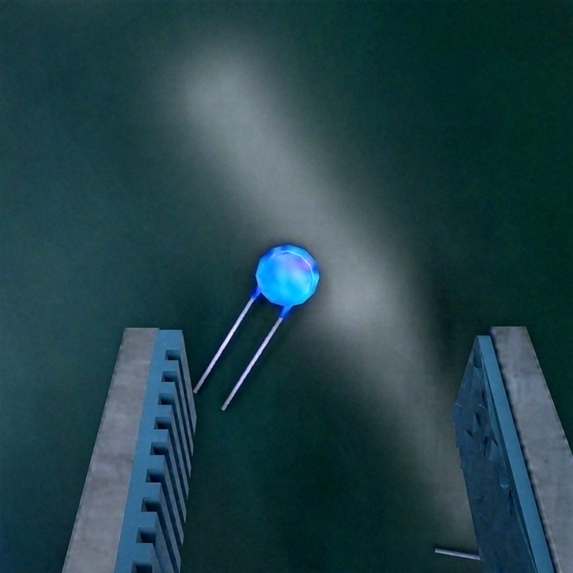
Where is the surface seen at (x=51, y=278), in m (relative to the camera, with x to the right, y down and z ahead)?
(-0.050, -0.002, 0.146)

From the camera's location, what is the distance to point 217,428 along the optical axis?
15.2 cm

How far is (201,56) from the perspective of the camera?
13.8 cm

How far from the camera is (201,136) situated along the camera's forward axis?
14.1 centimetres

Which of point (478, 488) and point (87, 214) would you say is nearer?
point (478, 488)

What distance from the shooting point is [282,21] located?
137mm

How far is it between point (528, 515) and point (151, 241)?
0.09 m

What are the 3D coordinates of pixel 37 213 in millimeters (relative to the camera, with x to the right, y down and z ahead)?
(-52, -15, 143)

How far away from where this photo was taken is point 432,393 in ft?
0.49

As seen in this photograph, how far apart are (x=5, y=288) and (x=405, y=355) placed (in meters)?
0.09

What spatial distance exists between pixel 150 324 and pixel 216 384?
0.02 meters

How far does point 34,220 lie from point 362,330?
73 millimetres

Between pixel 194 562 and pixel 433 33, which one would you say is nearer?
pixel 433 33

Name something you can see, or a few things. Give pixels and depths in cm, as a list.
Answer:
- loose blue component (281, 282): 14.1 cm

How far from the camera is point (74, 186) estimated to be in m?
0.14

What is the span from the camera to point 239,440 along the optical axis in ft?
0.50

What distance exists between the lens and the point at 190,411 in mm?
116

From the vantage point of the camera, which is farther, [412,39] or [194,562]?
[194,562]
